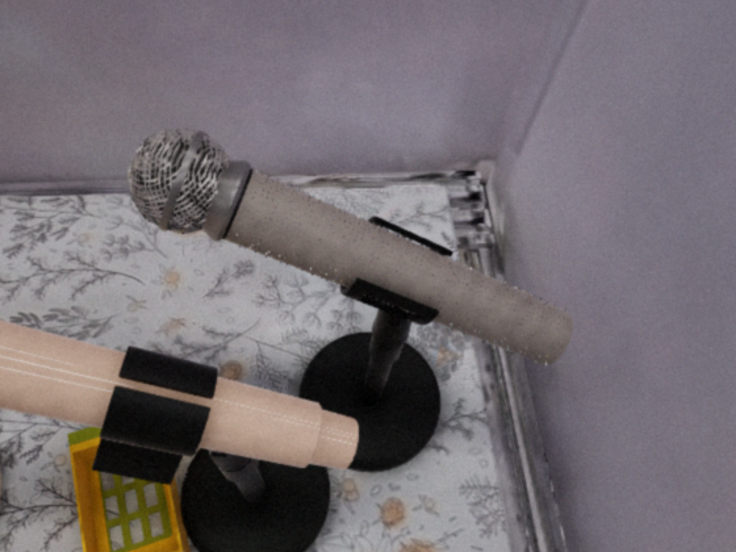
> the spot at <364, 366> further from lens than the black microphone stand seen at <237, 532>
yes
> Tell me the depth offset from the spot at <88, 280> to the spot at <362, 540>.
-9cm
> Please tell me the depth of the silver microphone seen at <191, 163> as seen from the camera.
26cm
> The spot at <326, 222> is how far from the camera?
29cm
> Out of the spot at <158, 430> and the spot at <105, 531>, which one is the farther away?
the spot at <105, 531>
